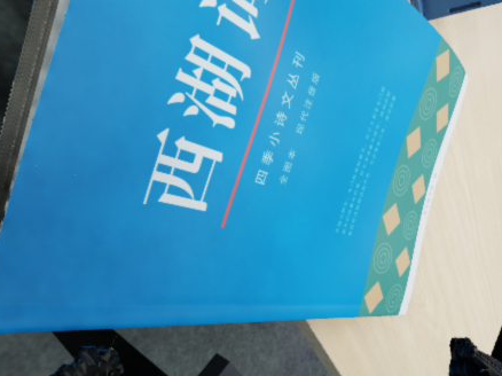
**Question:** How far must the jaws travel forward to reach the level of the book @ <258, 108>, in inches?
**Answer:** 2.9 in or so.

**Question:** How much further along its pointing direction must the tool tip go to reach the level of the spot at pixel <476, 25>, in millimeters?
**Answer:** About 344 mm.

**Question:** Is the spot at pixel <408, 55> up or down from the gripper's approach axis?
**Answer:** The gripper should go up.

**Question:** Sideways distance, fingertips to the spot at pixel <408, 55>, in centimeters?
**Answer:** It comes to 6.5 cm to the right.

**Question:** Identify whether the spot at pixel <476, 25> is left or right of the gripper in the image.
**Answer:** Confirmed: right.

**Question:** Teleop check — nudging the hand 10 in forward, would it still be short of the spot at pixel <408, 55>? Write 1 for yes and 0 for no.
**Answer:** 0

